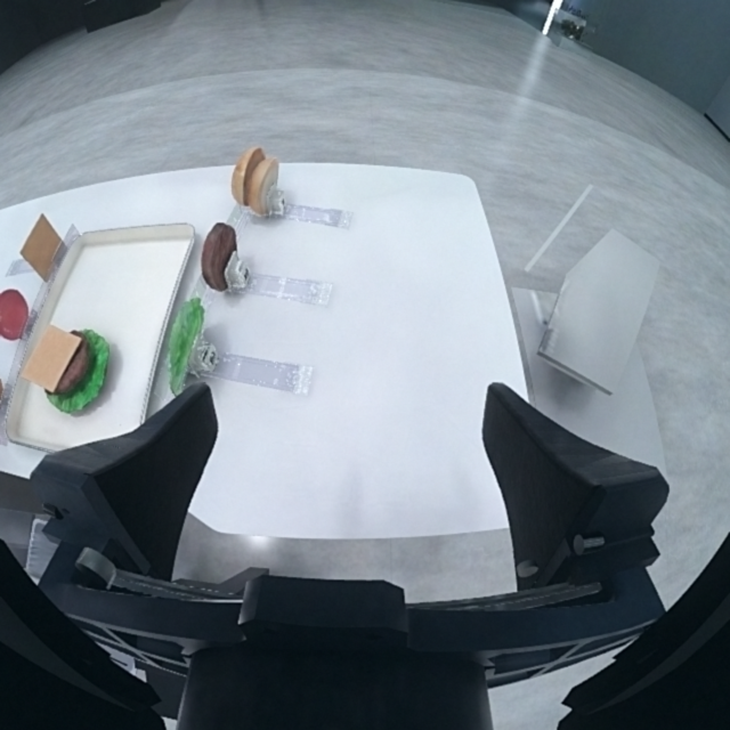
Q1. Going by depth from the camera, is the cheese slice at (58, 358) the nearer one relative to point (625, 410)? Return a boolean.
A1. true

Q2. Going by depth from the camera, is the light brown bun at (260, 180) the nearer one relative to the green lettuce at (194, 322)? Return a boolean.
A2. false

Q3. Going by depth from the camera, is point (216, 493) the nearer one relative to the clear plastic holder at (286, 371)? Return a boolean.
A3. true

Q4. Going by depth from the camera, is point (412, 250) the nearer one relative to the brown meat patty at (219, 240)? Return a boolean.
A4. false

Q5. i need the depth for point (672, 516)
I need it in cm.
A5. 110.4 centimeters

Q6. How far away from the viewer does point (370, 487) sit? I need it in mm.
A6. 389 millimeters

